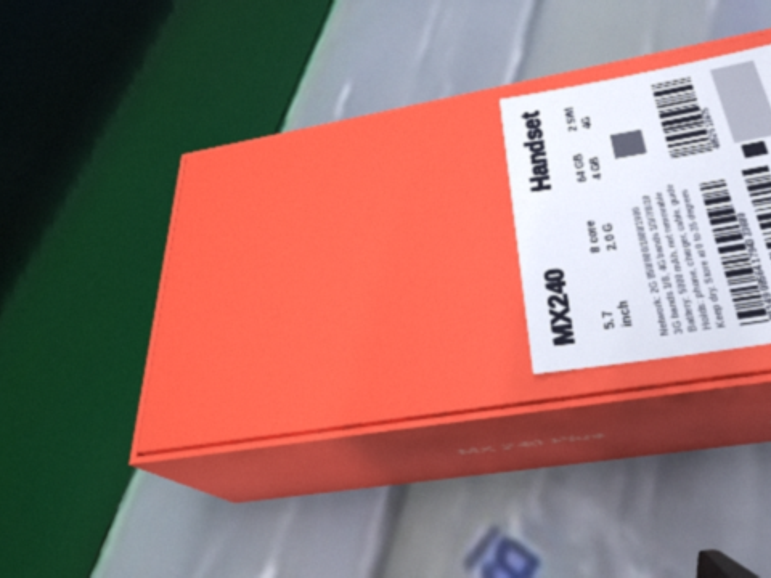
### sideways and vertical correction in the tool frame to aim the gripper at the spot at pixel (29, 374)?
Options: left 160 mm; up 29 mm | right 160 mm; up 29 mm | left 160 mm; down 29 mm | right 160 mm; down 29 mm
left 160 mm; down 29 mm

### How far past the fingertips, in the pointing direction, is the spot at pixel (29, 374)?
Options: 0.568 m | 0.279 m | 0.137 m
0.137 m

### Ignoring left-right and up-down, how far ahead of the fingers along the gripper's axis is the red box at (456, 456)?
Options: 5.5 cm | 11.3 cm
5.5 cm

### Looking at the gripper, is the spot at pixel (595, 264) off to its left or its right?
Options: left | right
right

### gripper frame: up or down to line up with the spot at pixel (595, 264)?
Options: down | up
up

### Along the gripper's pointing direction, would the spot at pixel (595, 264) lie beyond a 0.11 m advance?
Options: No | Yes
No

